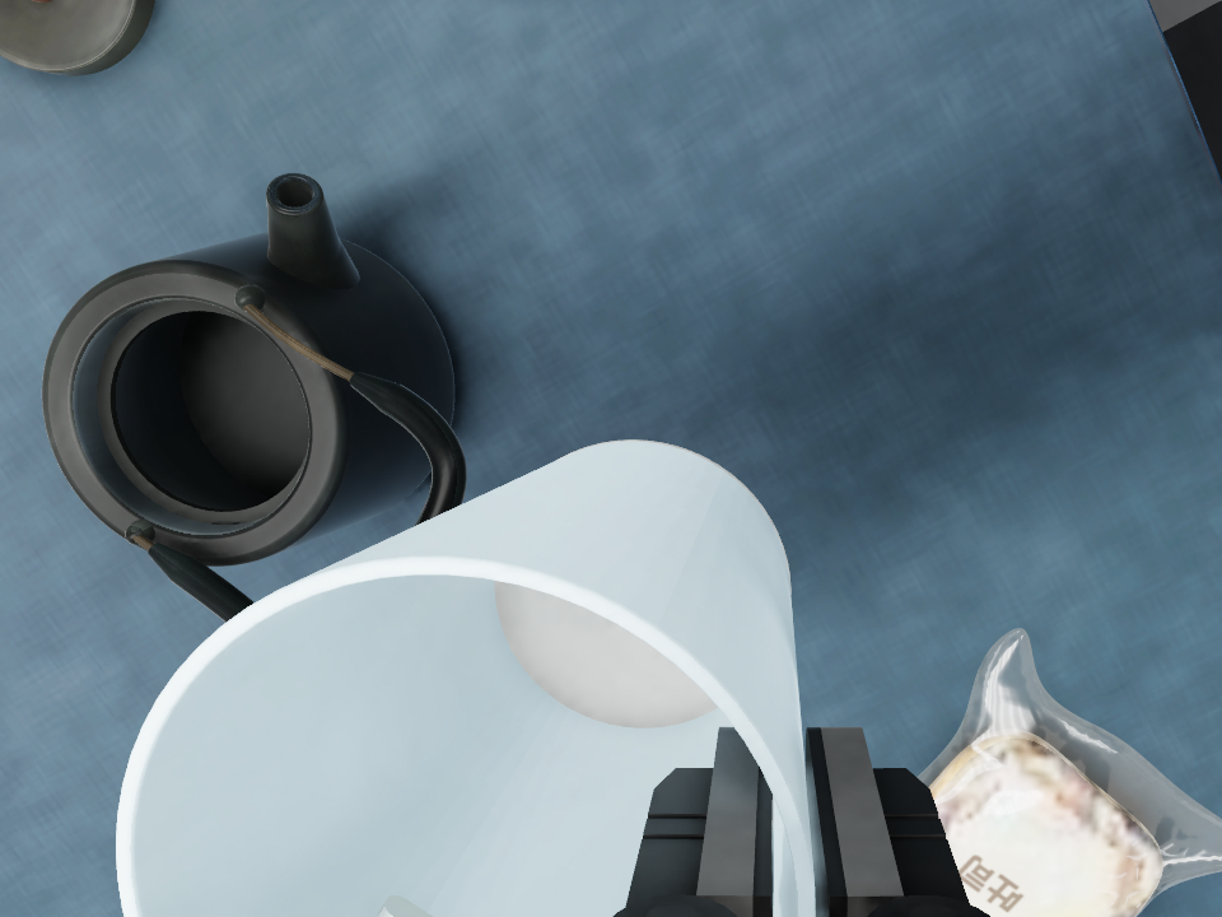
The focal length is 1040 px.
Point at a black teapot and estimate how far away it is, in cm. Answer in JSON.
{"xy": [303, 368], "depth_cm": 25.6}
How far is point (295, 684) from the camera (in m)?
0.139
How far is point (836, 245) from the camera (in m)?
0.310
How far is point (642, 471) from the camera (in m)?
0.170
